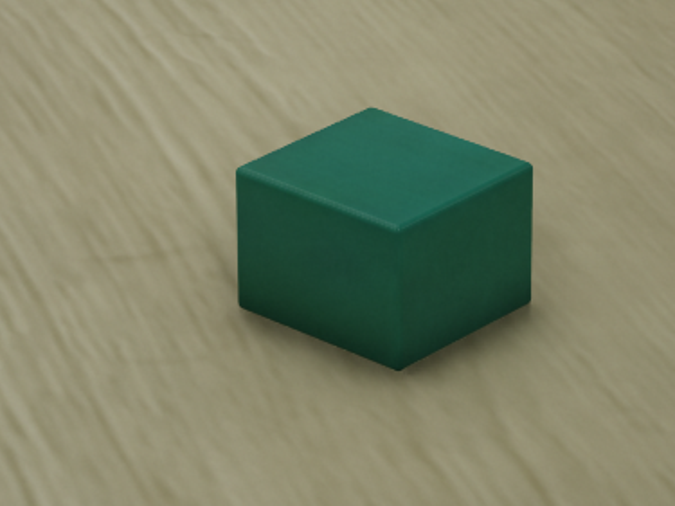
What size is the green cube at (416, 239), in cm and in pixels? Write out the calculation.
True span ≈ 4.6 cm
Endpoints: (237, 239), (532, 239)
Span in the image = 532 - 237 = 295 px
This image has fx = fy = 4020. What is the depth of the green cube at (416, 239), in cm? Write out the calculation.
Depth = focal length × true span / span in the image = 4020 × 4.6 / 295 = 62.7 cm
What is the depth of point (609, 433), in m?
0.594
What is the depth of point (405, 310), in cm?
60.9
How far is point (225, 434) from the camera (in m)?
0.596
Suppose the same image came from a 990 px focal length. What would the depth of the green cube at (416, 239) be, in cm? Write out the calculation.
Depth = focal length × true span / span in the image = 990 × 4.6 / 295 = 15.4 cm
